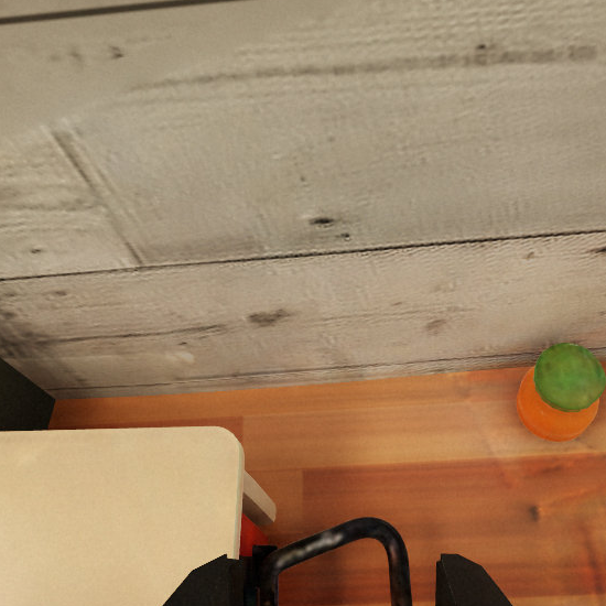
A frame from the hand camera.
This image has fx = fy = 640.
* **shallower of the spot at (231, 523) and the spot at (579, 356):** spot at (231, 523)
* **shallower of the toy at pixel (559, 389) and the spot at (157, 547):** spot at (157, 547)
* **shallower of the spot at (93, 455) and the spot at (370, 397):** spot at (93, 455)
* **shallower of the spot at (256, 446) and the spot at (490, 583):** spot at (490, 583)
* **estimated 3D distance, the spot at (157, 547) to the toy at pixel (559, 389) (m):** 0.177
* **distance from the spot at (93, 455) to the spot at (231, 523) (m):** 0.058
